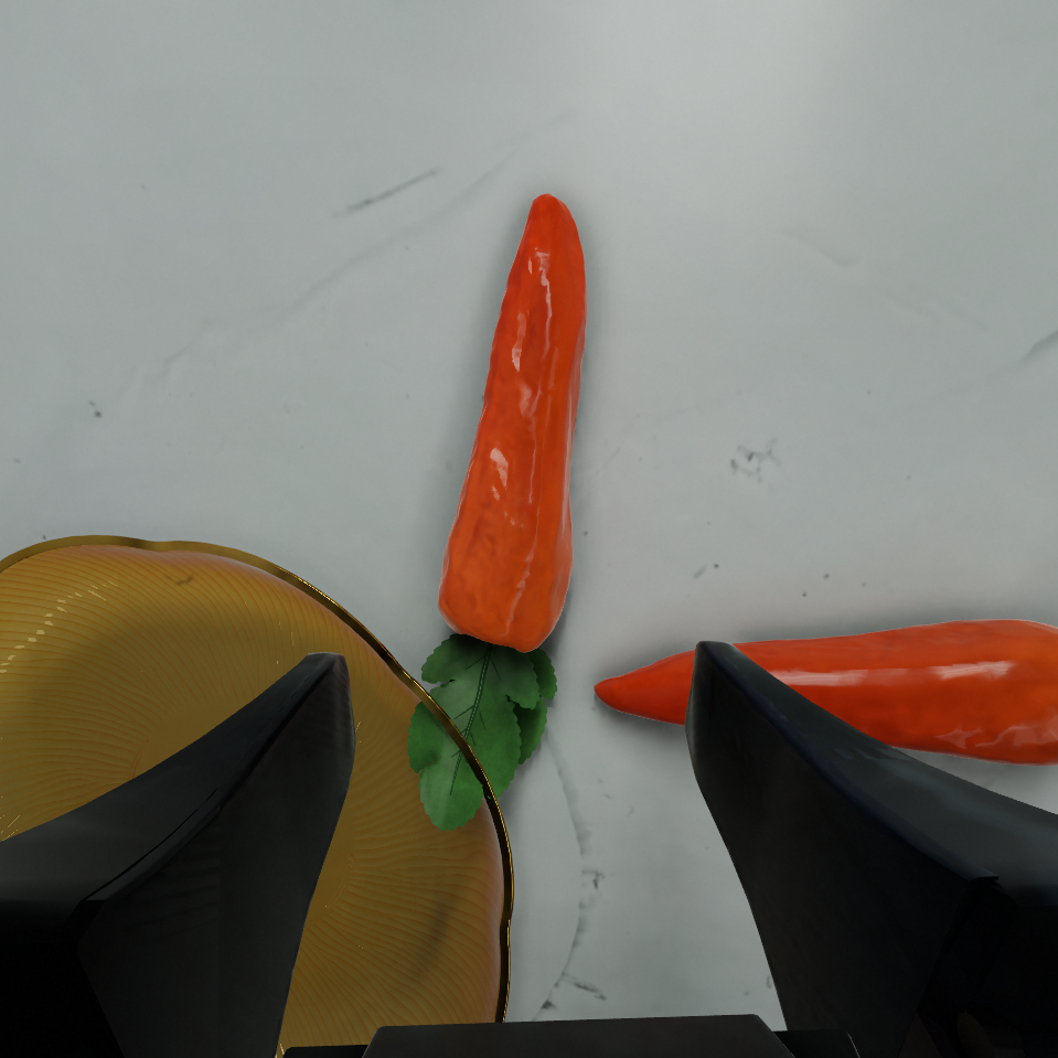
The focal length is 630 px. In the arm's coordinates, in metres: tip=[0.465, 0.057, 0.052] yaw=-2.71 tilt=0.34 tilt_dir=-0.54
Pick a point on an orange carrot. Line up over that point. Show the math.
Orange carrot: at (546, 298)
Going straight down, the gripper lands at: (574, 585)
Gap right in the picture ≈ -0.004 m
Gap up in the picture ≈ 0.090 m
Picture right, in the arm's axes = (cos(yaw), sin(yaw)) = (cos(-2.71), sin(-2.71)) = (-0.908, -0.418)
Picture up, in the arm's axes = (-sin(yaw), cos(yaw)) = (0.418, -0.908)
Move = gap right × picture right + gap up × picture up = -0.004 × (-0.908, -0.418) + 0.090 × (0.418, -0.908) = (0.041, -0.080) m
Goal = tip + move = (0.465, 0.057) + (0.041, -0.080) = (0.506, -0.023) m
Distance to move = √(0.041² + (-0.080)²) = 0.090 m
Lined up to begin with (within 0.02 m)? 0.090 ≥ 0.02, so no
